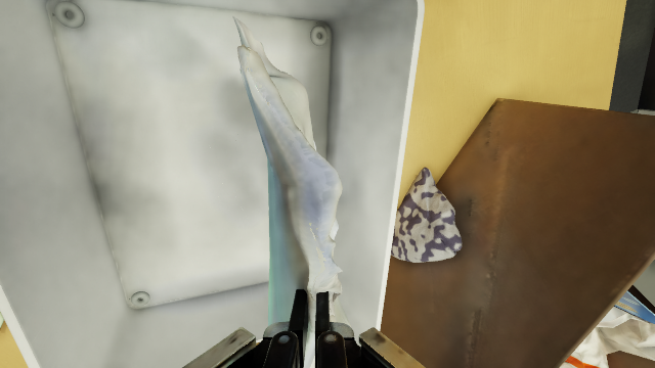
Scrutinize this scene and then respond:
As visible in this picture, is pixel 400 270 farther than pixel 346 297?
Yes

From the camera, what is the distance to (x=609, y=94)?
57.9cm

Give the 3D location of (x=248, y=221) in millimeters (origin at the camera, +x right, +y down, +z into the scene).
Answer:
(-105, 49, 388)

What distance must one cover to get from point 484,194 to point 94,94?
1.587 feet

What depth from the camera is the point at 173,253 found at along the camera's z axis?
1.211 feet

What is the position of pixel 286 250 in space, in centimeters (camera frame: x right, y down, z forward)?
(-2.7, 4.3, 18.8)

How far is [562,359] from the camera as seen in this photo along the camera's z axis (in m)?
0.28

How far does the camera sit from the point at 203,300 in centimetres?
40.4

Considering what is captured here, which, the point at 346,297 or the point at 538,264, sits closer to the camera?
the point at 538,264

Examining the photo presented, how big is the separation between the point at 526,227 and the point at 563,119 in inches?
6.03

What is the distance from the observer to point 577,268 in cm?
30.1

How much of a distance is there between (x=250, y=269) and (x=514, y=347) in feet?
1.09

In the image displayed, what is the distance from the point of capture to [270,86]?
137 mm

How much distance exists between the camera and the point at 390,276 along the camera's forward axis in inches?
19.14

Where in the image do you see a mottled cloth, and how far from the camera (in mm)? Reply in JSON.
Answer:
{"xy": [425, 224], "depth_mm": 436}

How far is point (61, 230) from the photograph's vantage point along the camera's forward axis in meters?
0.25

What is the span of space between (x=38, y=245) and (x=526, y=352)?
17.66 inches

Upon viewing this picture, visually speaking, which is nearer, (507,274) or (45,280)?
(45,280)
